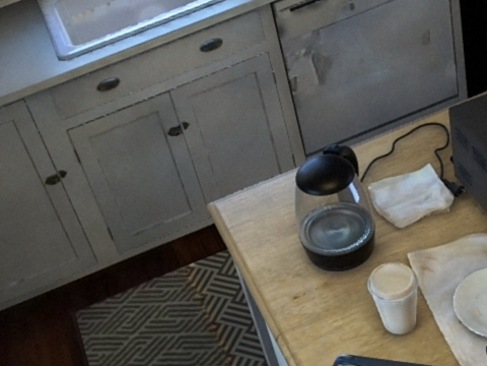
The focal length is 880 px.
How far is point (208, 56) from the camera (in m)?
2.853
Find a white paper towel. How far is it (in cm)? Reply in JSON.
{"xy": [430, 192], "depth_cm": 186.9}
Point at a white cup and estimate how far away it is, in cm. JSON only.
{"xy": [405, 314], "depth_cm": 157.9}
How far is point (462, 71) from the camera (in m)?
3.200
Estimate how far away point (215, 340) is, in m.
2.898
